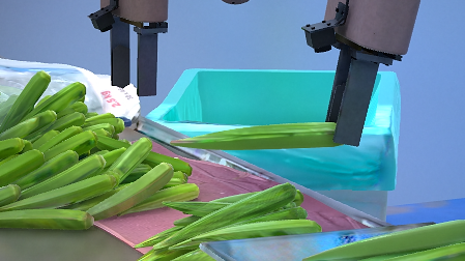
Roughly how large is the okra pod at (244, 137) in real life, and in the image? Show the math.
Physical span: about 15.5 cm
Endpoints: (175, 140), (334, 134)
Span in pixels = sqrt((334 - 175)^2 + (140 - 134)^2) = 159 px
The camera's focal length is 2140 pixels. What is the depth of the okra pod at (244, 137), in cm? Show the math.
Depth = focal length * physical span / span in pixels = 2140 * 15.5 / 159 = 208.6 cm
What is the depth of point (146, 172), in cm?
262.2
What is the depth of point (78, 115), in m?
2.69
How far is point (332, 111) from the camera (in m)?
2.06
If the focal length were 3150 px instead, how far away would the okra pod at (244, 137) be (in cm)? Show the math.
Depth = focal length * physical span / span in pixels = 3150 * 15.5 / 159 = 307.1 cm
